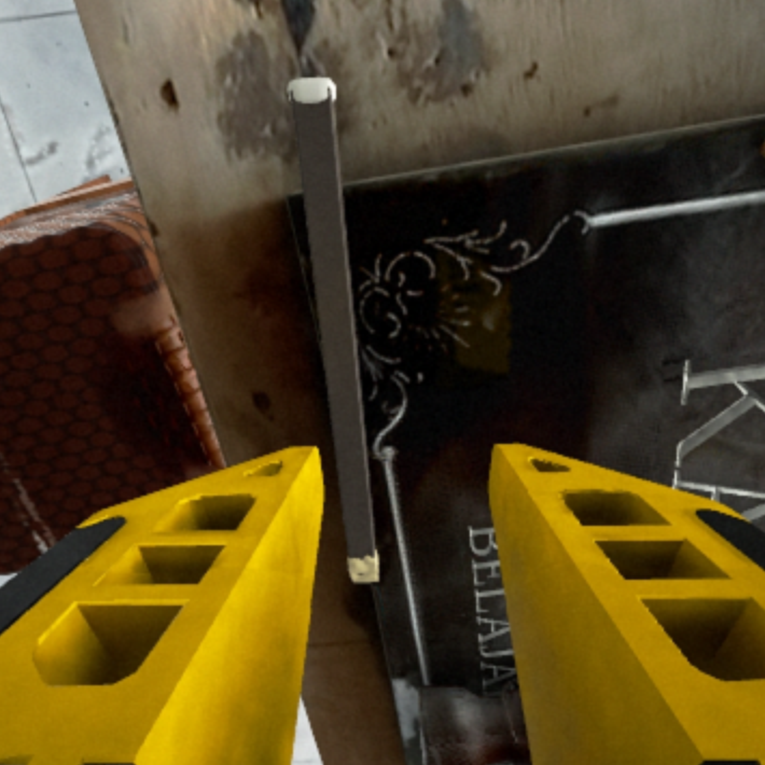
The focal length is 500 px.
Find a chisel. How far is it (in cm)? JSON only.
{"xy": [354, 457], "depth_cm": 13.1}
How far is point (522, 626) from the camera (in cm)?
7.8
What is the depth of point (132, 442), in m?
0.376
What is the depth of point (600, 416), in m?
0.133
